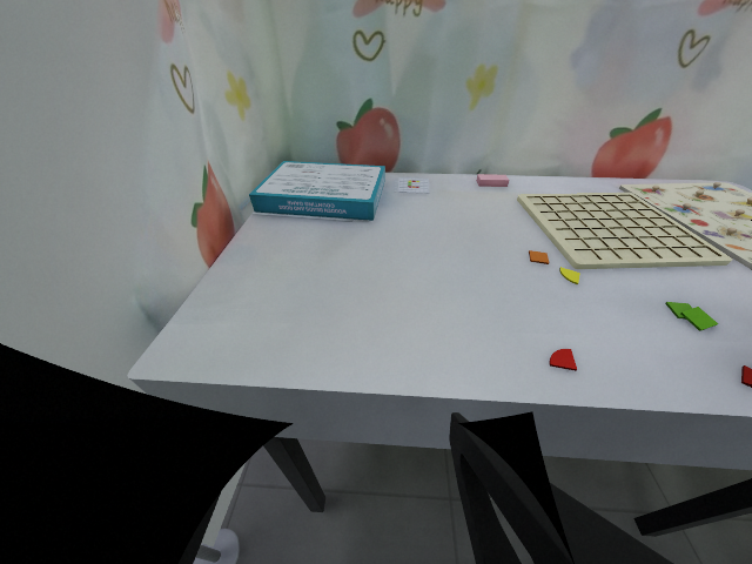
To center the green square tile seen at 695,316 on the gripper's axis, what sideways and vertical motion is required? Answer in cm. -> right by 37.9, down by 4.6
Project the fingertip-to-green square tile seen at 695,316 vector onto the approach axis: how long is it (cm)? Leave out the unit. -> 21.1
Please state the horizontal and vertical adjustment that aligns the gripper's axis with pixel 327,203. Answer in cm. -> left by 6.9, up by 6.8
